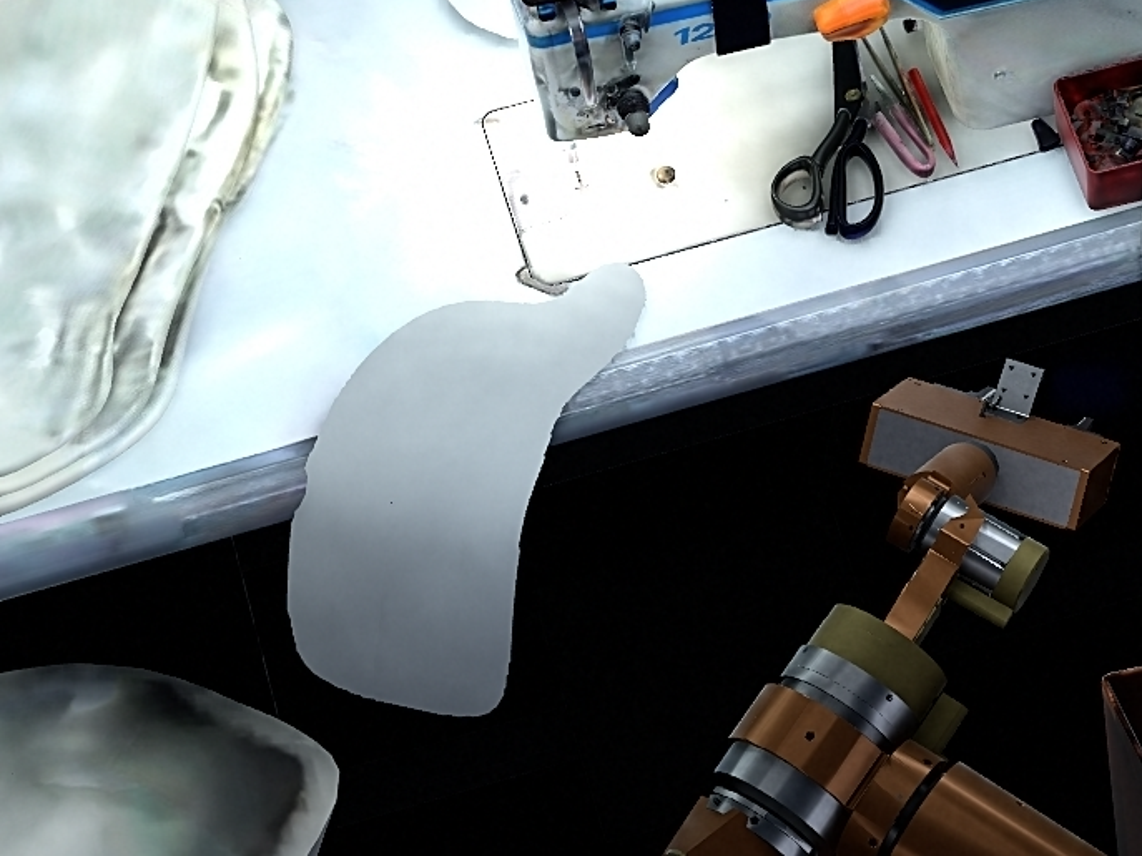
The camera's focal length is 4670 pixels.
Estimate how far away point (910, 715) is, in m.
2.485
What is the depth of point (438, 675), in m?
3.356
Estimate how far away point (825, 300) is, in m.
3.396
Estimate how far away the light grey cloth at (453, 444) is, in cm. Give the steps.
Real size ≈ 30.5 cm
Edges: (362, 696), (505, 301)
Size in pixels = √((505 − 362)² + (696 − 301)²) = 420 px
Distance from the camera = focal length × real size ÷ size in pixels = 4670 × 30.5 ÷ 420 = 339.1 cm
